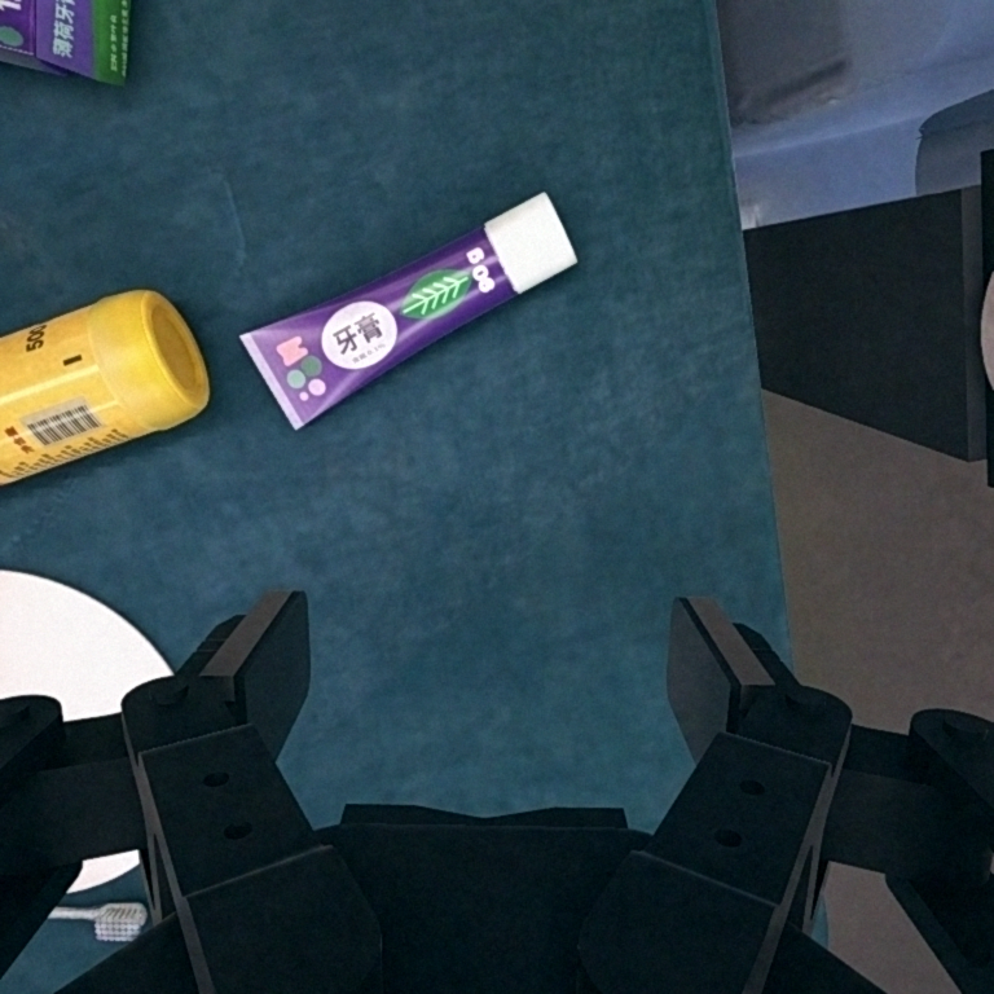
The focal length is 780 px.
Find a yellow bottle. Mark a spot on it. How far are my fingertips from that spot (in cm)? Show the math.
Where the fingertips would meet: at (489, 638), depth ≈ 15.3 cm
Yellow bottle: at (118, 341), depth ≈ 32.8 cm
Ahead = object depth − fingertip depth = 32.8 − 15.3 = 17.5 cm
Right of the fingertips ≈ -15.7 cm
Down from the fingertips ≈ -9.3 cm
Straight-line distance = √(ahead² + right² + down²) = √(17.5² + (-15.7)² + (-9.3)²) = 25.3 cm
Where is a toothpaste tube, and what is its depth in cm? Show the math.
Location: (460, 276)
Edges: (267, 383), (503, 269)
Size in pixels = √((503 − 267)² + (383 − 269)²) = 262 px
Real size ≈ 12.9 cm
Depth = focal length × real size ÷ size in pixels = 780 × 12.9 ÷ 262 = 38.4 cm
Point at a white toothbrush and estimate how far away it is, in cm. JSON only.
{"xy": [113, 923], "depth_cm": 45.7}
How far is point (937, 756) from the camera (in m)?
0.10
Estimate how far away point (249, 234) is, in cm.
37.5
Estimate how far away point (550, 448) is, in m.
0.41
